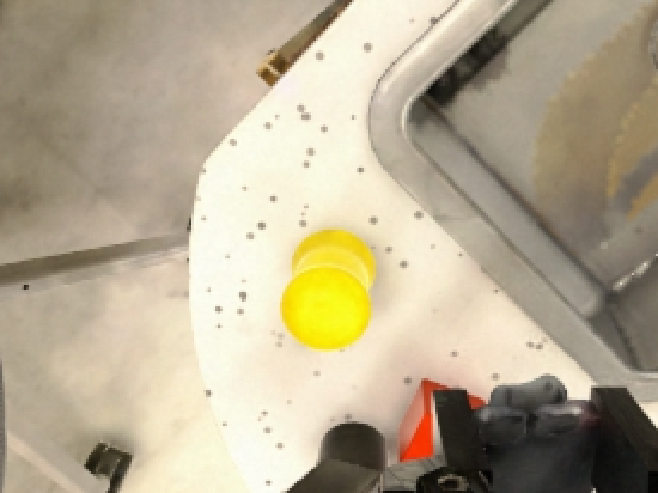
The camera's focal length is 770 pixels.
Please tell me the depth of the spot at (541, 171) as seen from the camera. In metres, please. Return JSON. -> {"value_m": 0.360}
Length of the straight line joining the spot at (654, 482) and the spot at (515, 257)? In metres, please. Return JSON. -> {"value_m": 0.183}
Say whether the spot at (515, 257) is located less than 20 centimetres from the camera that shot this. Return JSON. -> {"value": false}
